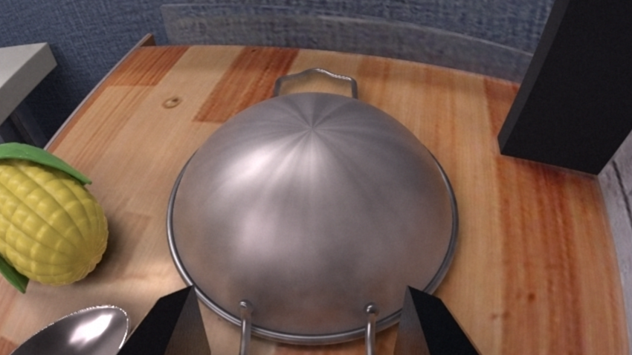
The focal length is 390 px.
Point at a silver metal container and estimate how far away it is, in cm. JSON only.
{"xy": [356, 226], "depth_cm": 9.8}
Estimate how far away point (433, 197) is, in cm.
11.2
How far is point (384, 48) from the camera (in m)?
0.20
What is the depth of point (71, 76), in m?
0.27
